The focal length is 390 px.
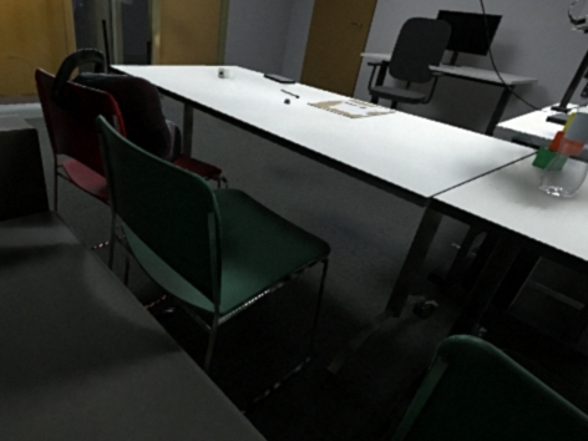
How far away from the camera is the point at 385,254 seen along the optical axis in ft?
6.909

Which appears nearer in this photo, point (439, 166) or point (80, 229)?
point (439, 166)

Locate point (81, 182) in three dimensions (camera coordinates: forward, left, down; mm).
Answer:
(1262, 753, -134)

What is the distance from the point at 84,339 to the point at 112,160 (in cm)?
43.3

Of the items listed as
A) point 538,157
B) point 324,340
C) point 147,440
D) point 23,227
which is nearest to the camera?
point 147,440

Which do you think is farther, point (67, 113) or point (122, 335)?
point (67, 113)

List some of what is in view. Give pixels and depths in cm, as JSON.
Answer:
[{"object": "green chair", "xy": [243, 241], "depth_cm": 108.2}, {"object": "bottle", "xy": [587, 143], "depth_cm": 92.1}]

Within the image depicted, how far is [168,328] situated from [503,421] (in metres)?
1.136

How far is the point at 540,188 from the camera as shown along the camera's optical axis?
1010mm

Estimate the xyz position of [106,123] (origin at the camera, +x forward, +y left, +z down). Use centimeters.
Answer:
(80.3, 41.7, -21.3)

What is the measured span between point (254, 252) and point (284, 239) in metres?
0.108

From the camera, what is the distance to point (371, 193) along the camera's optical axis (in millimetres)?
2836

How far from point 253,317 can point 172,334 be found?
32.1cm

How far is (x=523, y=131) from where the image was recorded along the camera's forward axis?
1540mm

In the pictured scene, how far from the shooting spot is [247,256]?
1024 millimetres

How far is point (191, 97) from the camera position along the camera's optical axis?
4.299 ft

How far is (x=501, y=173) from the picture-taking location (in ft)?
3.514

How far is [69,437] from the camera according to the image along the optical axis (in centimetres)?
56.6
